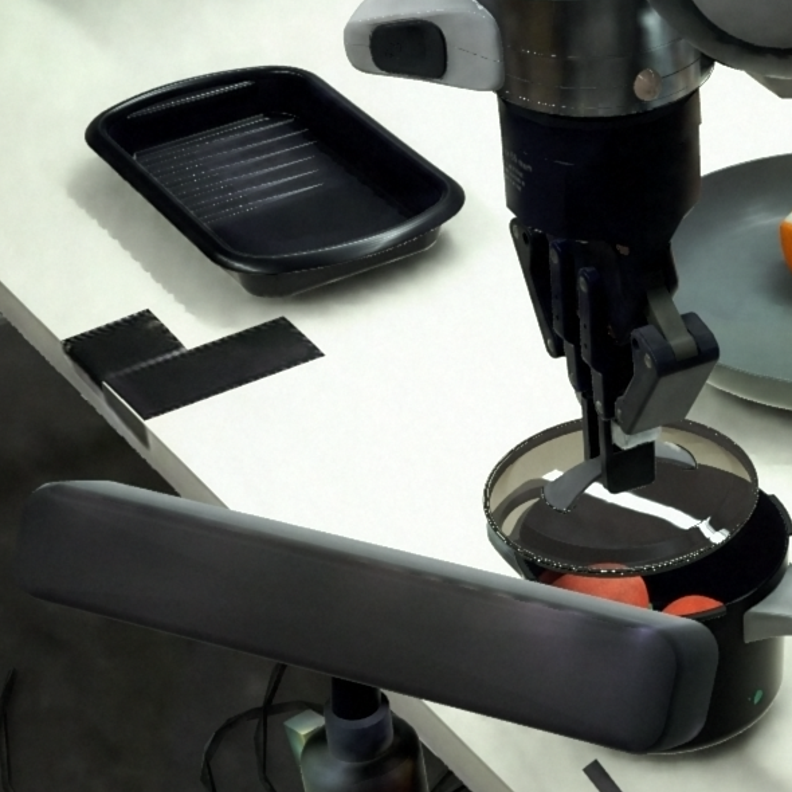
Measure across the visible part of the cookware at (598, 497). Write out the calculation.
Real size ≈ 11.2 cm
Endpoints: (481, 496), (757, 500)
Apparent size = √((757 - 481)² + (500 - 496)²) = 276 px
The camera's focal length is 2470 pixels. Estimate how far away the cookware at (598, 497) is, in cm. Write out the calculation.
Depth = focal length × real size / apparent size = 2470 × 11.2 / 276 = 100.2 cm
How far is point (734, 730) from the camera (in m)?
1.04
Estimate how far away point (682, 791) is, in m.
1.03
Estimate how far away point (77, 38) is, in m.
1.64
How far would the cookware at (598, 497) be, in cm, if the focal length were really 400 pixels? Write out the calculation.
Depth = focal length × real size / apparent size = 400 × 11.2 / 276 = 16.2 cm
